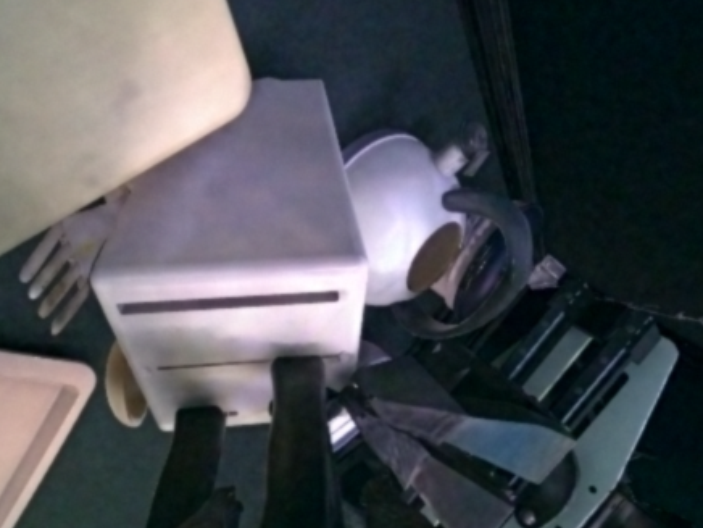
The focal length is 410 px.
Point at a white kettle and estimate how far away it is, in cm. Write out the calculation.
Location: (395, 191)
Edges: (428, 147), (459, 335)
Size in pixels = sqrt((459 - 428)**2 + (335 - 147)**2) = 191 px
Physical size ~ 12.0 cm
Depth = focal length * physical size / size in pixels = 410 * 12.0 / 191 = 25.8 cm
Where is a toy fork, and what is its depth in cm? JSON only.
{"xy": [79, 238], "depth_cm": 11.1}
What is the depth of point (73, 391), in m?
0.220
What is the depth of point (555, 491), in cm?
15.8
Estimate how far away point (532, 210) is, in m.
0.341
